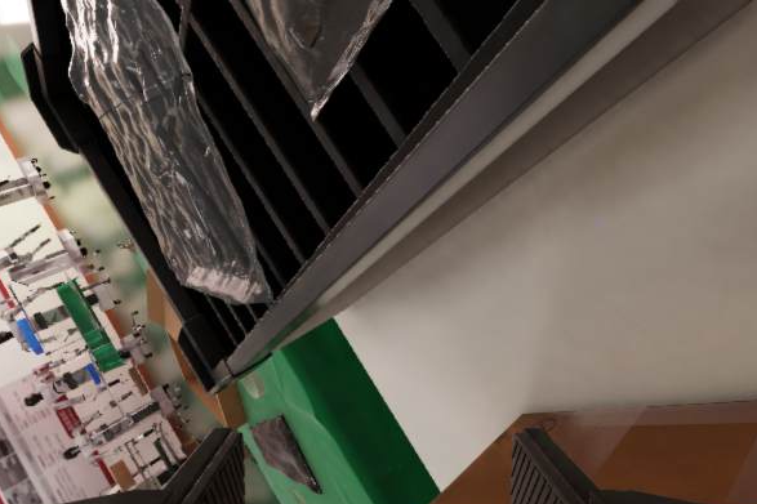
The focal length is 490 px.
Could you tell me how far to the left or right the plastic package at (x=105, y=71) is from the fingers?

left 151 millimeters

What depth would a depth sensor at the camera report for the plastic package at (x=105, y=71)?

about 281 millimeters

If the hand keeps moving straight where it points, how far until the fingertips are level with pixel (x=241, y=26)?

about 185 millimeters

